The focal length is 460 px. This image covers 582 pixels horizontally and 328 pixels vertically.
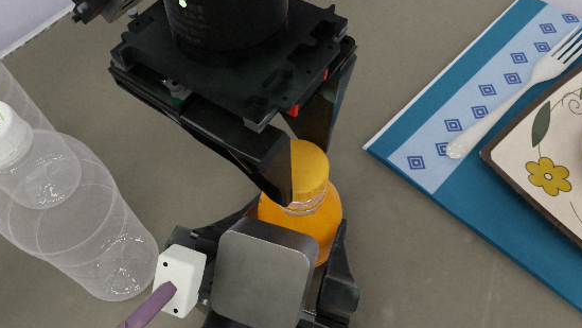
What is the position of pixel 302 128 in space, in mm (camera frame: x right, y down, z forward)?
(7, -23, 294)

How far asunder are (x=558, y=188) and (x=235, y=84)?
0.330 metres

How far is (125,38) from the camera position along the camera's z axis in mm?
221

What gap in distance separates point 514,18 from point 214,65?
1.448ft

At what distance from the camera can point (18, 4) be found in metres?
0.578

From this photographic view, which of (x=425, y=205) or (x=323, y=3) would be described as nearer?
(x=425, y=205)

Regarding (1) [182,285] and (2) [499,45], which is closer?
(1) [182,285]

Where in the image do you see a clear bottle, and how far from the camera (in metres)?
[73, 231], 0.257 metres

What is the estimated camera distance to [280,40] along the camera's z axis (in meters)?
0.217

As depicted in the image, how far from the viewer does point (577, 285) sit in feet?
1.213

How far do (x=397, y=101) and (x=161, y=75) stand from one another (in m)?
0.300

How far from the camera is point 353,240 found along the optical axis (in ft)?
1.305

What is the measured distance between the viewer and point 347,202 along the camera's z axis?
416 millimetres

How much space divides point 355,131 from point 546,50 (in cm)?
23.1

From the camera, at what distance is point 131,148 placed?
0.452 metres

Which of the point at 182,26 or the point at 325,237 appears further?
the point at 325,237

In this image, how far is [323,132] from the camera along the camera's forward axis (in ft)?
0.930

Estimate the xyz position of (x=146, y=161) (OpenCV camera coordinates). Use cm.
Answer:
(-14.2, -0.2, 44.4)
